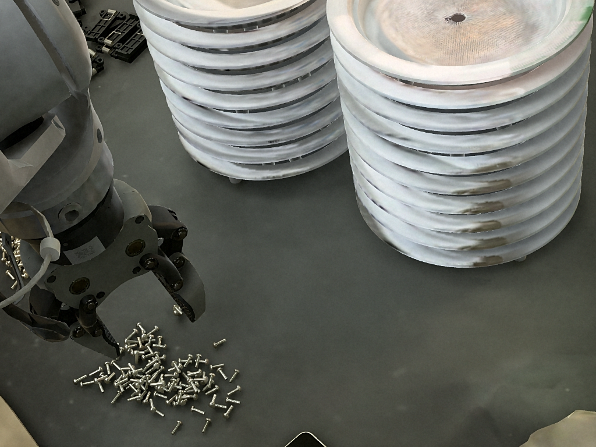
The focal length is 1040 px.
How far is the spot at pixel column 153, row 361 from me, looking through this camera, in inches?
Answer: 31
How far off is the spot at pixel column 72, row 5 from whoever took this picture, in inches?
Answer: 43
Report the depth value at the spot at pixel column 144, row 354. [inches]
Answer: 31
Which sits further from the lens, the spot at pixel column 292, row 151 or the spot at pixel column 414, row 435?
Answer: spot at pixel column 292, row 151
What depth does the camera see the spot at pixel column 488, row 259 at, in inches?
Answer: 30
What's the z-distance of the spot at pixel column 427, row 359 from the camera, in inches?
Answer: 30
